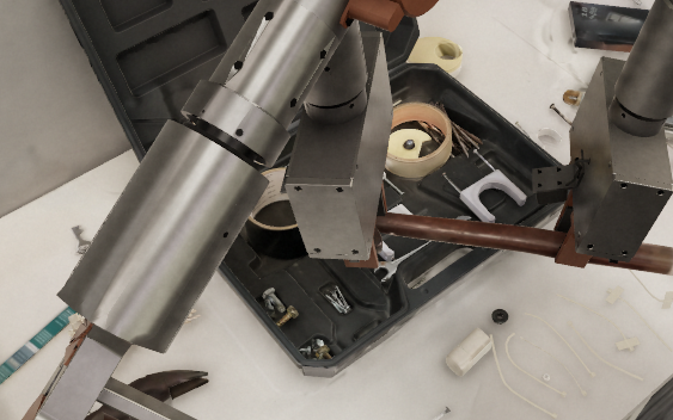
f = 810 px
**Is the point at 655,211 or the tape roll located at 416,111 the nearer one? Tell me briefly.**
It's the point at 655,211.

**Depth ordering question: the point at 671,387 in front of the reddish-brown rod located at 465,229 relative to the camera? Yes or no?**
no

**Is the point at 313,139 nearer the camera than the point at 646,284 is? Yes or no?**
yes

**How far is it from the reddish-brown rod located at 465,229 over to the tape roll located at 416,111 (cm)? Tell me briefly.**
Estimated: 27.9 centimetres.

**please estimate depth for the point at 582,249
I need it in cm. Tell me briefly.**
61.2 centimetres or so.

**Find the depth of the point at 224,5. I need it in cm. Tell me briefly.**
It's roughly 85.2 centimetres from the lens.

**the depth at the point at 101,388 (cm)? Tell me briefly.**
Its depth is about 37.5 centimetres.

